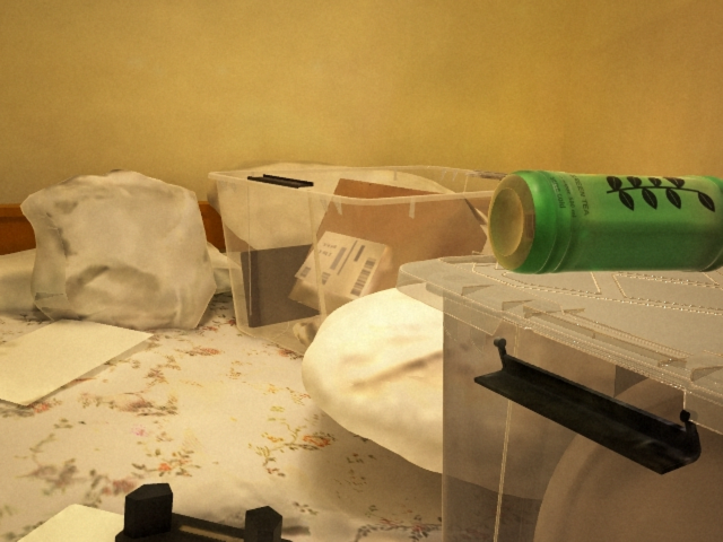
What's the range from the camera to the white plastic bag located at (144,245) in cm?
115.6 centimeters

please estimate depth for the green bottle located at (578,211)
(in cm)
44.0 centimeters

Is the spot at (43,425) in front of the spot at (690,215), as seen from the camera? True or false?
false

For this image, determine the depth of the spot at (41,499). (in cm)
68.2 centimeters

